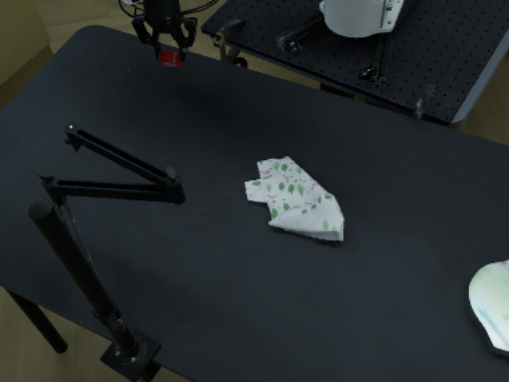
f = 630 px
Hey, how wide's the white crumpled cloth, in cm? Number only. 12
Let me check the distance from the black upright pole at (74, 257) to the white crumpled cloth at (282, 188). I need it in cm. Number only. 53
Which is more close to camera, the black upright pole at (74, 257) or the white crumpled cloth? black upright pole
